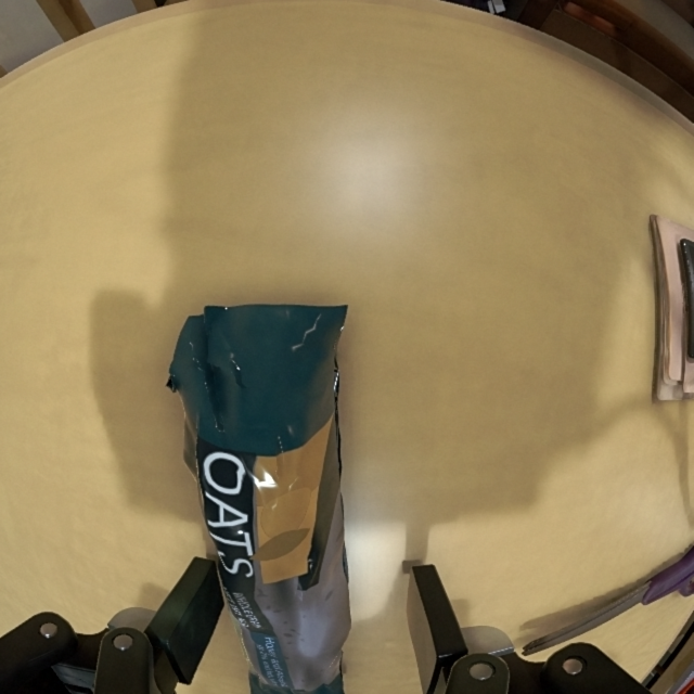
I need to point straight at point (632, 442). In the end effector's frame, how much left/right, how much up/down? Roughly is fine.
The sideways and vertical offset from the gripper's axis to point (632, 442) is 12 centimeters right and 4 centimeters up.
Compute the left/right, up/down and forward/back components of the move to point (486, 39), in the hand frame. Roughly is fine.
It needs 7 centimeters right, 20 centimeters up and 1 centimeter forward.
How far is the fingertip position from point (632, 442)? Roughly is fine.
Something like 13 centimeters.
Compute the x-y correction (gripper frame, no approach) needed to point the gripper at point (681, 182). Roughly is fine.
I'd say 18 centimeters right and 16 centimeters up.
